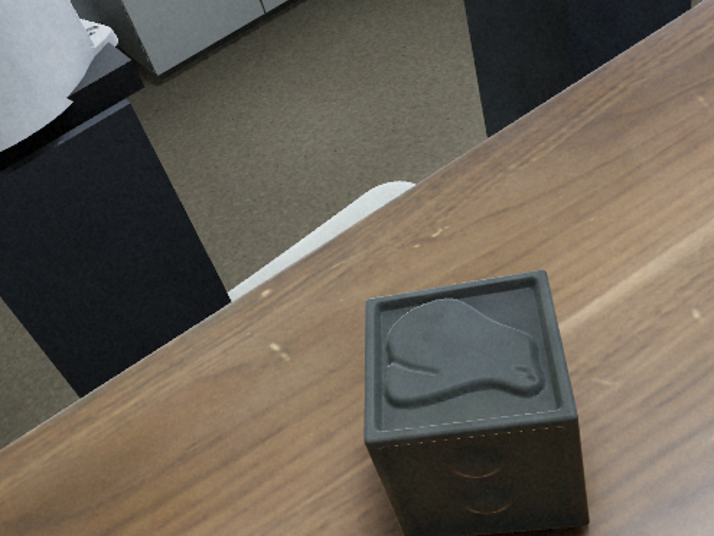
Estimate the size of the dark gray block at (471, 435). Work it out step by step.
True size: about 7.4 cm
Edge pixels: (455, 284), (482, 534)
Apparent size = sqrt((482 - 455)^2 + (534 - 284)^2) = 251 px
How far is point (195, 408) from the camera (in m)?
0.31
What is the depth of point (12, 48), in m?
0.48
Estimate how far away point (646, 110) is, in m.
0.35
